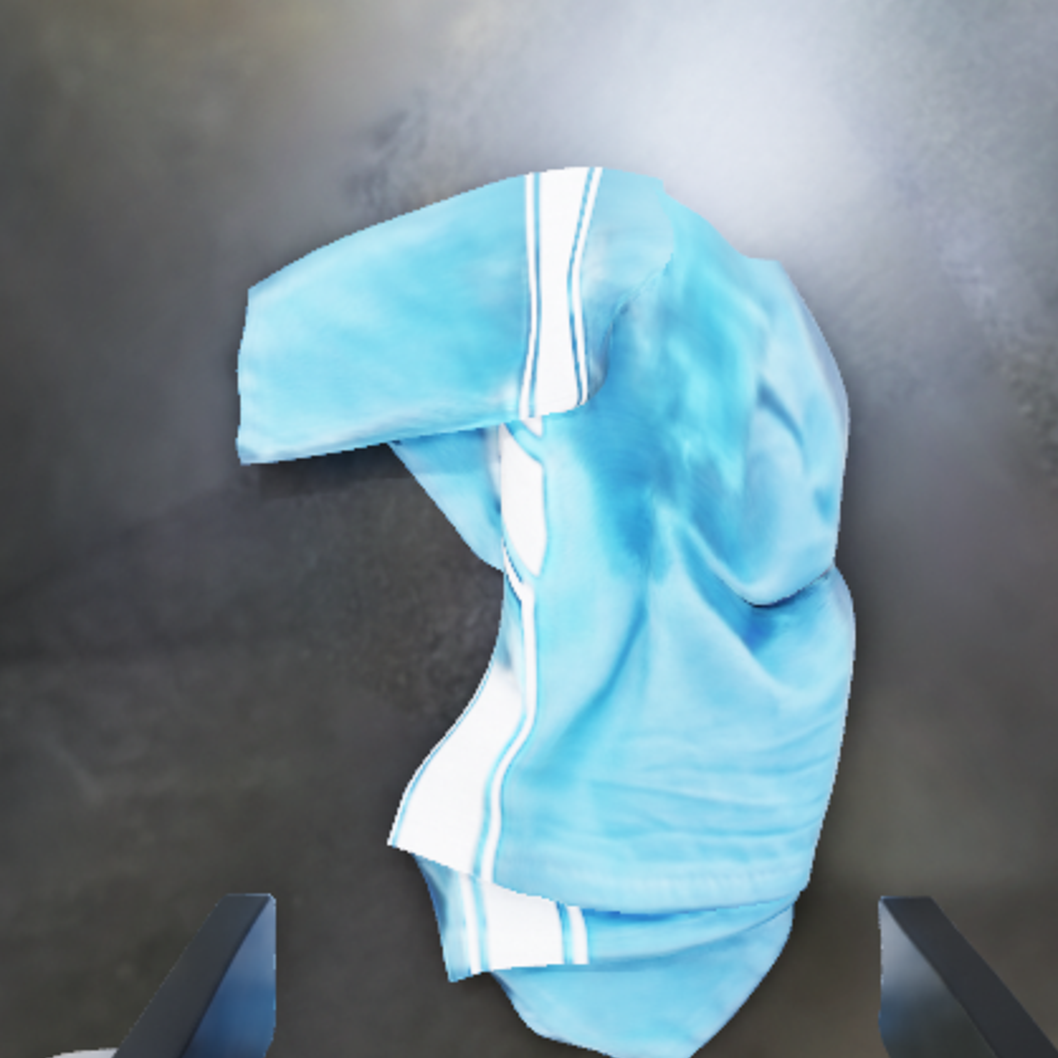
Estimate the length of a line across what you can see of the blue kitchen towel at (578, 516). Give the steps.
Actual size ≈ 29.5 cm
Edge pixels: (455, 196), (758, 984)
Size in pixels = √((758 − 455)² + (984 − 196)²) = 844 px
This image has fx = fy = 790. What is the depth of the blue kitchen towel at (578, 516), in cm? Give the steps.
Distance from the camera = focal length × actual size / size in pixels = 790 × 29.5 / 844 = 27.6 cm
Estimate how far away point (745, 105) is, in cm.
30.2
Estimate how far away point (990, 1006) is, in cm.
9.0
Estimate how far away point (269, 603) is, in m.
0.307
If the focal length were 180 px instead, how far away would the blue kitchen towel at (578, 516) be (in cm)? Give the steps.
Distance from the camera = focal length × actual size / size in pixels = 180 × 29.5 / 844 = 6.3 cm
